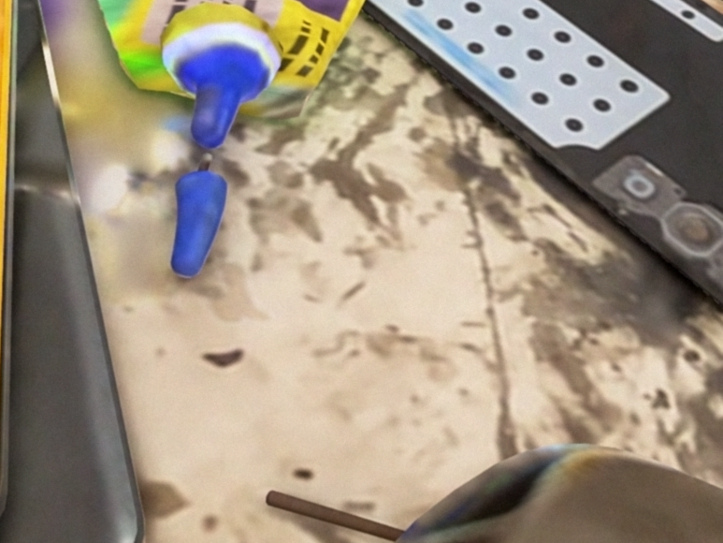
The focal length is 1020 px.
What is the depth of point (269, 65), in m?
0.209
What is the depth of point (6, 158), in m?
0.182
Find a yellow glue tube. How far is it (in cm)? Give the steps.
Position in the image: (257, 1)
Opposite edges: (103, 16), (329, 61)
Size in pixels = √((329 − 103)² + (61 − 16)²) = 230 px
Physical size ≈ 5.1 cm
Distance from the camera = focal length × physical size ÷ size in pixels = 1020 × 5.1 ÷ 230 = 22.6 cm
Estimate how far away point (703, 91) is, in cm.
23.7
